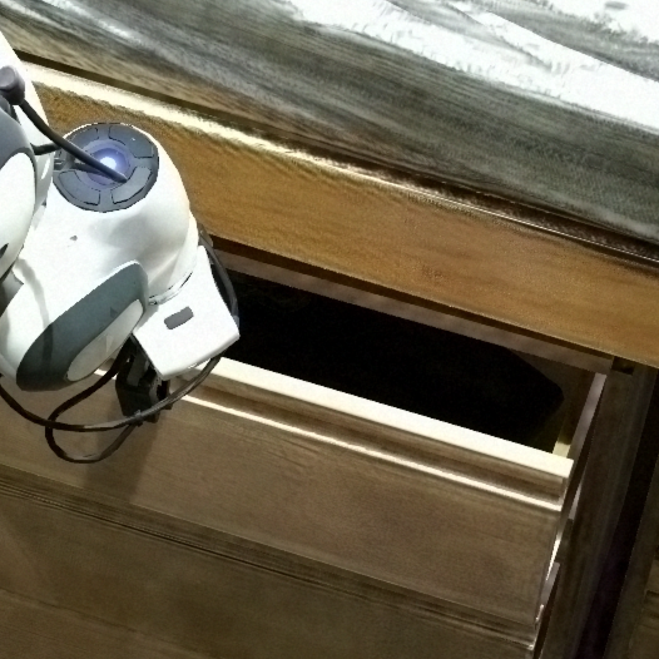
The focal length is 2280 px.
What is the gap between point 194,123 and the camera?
1770mm

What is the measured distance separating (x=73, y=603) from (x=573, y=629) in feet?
1.614

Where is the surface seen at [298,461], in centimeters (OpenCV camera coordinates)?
(-2.6, 11.1, 190.7)

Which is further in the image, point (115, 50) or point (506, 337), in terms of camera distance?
point (506, 337)

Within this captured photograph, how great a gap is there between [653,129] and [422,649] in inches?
27.28

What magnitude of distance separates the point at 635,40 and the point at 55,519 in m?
0.830

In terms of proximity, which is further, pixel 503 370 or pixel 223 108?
pixel 503 370

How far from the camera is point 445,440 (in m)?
1.833

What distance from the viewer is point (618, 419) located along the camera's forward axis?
192.1 centimetres

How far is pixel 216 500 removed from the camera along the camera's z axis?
1976mm

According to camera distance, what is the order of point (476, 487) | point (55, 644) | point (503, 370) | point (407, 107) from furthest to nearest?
1. point (55, 644)
2. point (503, 370)
3. point (476, 487)
4. point (407, 107)

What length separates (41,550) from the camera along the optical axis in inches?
86.25

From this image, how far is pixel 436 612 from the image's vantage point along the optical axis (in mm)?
2072

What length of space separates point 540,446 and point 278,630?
1.017 ft

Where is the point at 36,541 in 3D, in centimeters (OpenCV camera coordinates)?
(-28.1, 20.4, 218.4)

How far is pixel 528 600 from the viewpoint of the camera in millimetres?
1932

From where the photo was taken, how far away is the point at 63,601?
2237 millimetres

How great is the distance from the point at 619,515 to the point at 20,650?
2.481ft

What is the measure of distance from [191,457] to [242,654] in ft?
1.077

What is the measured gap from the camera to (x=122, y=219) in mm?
1450

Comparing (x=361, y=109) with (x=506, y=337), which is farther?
(x=506, y=337)

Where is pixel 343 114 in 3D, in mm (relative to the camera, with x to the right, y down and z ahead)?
(11, -162, 1718)

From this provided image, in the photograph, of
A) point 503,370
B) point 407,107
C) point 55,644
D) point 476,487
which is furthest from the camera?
point 55,644
